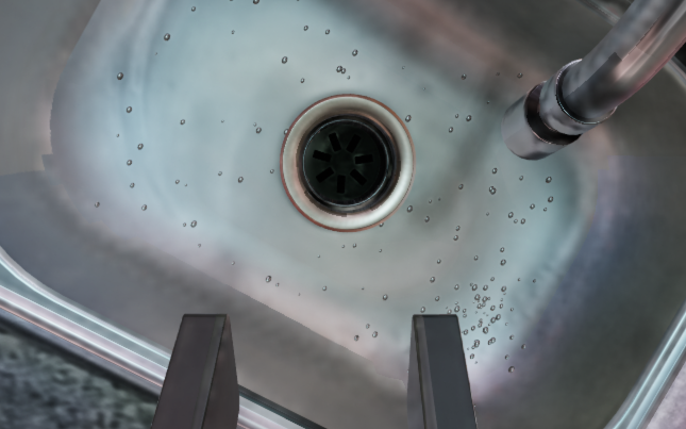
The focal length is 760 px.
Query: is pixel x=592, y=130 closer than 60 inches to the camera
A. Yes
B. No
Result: A.
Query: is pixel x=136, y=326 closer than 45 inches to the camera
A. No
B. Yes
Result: B.
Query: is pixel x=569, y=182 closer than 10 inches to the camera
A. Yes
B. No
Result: B.
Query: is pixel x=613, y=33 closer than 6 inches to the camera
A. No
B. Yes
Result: A.
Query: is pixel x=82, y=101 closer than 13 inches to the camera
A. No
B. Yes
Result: A.
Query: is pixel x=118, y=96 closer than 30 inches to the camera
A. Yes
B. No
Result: A.
